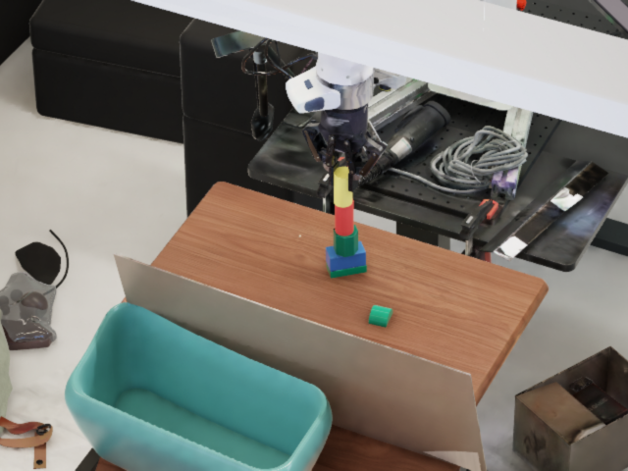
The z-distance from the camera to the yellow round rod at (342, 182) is 4.47 metres.
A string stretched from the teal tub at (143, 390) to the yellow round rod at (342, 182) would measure 0.48 metres.
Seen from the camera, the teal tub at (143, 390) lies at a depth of 4.61 metres.
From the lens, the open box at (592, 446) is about 5.21 metres away.
